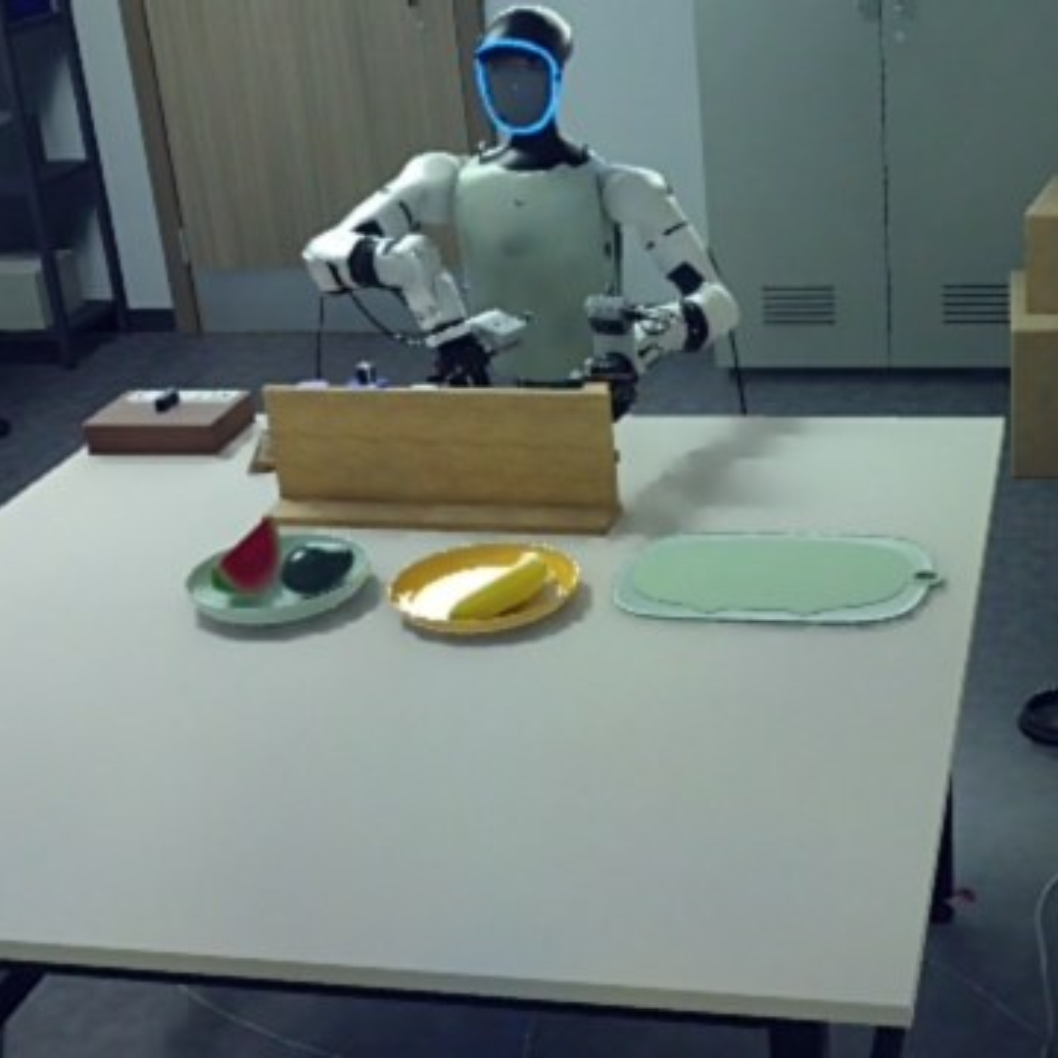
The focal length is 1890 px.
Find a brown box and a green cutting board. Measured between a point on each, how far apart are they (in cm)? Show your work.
Brown box: at (171, 412), depth ≈ 248.9 cm
Green cutting board: at (891, 577), depth ≈ 194.7 cm
Difference in the image plane ≈ 91.1 cm
Depth difference = 248.9 - 194.7 = 54.2 cm
Straight-line distance = sqrt(difference in the image plane^2 + depth difference^2) = sqrt(91.1^2 + 54.2^2) = 106.0 cm
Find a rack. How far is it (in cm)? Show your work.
Pixel: (468, 465)
Opposite edges: (273, 453), (617, 464)
Apparent span = sqrt((617 - 273)^2 + (464 - 453)^2) = 344 px
Physical span ≈ 42.0 cm
Depth = focal length * physical span / apparent span = 1890 * 42.0 / 344 = 230.8 cm
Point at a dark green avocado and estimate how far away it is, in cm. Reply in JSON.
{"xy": [307, 568], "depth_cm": 197.7}
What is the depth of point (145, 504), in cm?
231.1
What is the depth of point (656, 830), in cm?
154.3
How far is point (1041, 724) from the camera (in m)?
3.05
